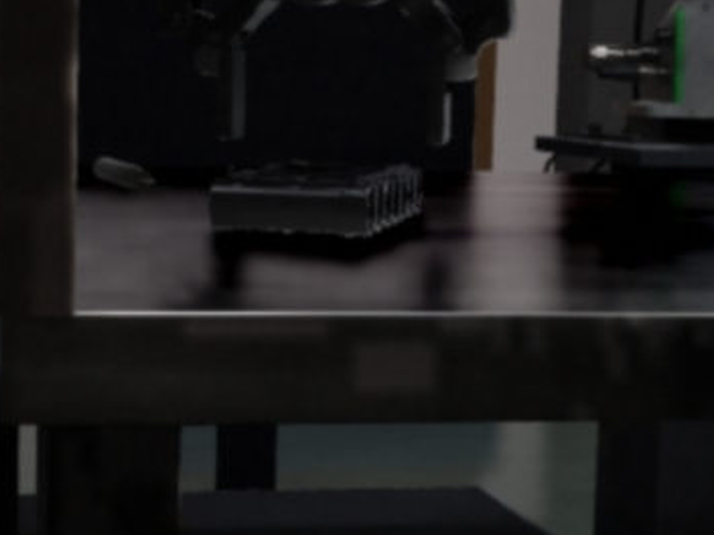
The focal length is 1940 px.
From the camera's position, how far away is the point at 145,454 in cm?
54.0

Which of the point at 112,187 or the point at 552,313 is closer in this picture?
the point at 552,313

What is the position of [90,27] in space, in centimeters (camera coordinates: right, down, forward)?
(-21.4, -19.3, 155.0)

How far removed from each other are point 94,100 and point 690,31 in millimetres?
474

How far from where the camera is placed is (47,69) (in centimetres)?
50.8

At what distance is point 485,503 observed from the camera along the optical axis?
159.2 cm

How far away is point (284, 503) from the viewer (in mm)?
1564

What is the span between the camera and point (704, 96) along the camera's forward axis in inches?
59.42

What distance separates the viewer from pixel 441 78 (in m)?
0.82

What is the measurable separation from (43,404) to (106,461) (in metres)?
0.03

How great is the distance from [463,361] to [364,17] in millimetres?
1080

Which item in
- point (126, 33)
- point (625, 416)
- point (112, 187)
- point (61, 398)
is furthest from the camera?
point (126, 33)

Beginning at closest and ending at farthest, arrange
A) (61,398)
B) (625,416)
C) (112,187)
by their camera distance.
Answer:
1. (61,398)
2. (625,416)
3. (112,187)

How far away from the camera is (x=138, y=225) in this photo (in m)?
0.80

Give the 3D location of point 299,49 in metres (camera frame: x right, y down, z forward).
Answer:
(-0.048, -0.179, 1.593)

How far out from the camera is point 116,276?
611 millimetres

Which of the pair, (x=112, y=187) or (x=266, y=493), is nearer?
(x=112, y=187)

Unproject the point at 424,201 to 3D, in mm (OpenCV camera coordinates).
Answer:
(34, -34, 990)

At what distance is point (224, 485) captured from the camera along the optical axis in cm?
162.9

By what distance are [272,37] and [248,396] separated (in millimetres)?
1075

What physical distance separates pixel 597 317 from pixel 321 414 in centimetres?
8.5

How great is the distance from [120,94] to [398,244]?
84.7cm
